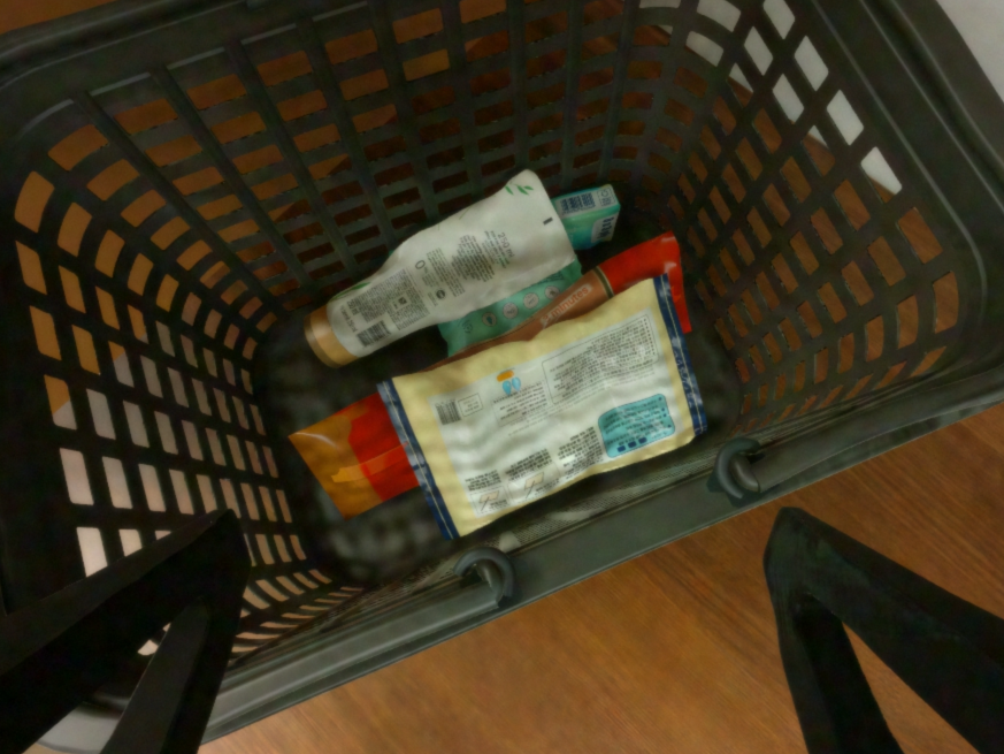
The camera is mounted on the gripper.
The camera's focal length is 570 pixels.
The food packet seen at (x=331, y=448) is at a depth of 381 mm.
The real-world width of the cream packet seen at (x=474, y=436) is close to 111 mm.
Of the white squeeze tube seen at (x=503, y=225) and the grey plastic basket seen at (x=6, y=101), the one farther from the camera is the white squeeze tube.
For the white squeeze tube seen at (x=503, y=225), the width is 67 mm.
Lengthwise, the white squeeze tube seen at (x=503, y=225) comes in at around 206 mm.
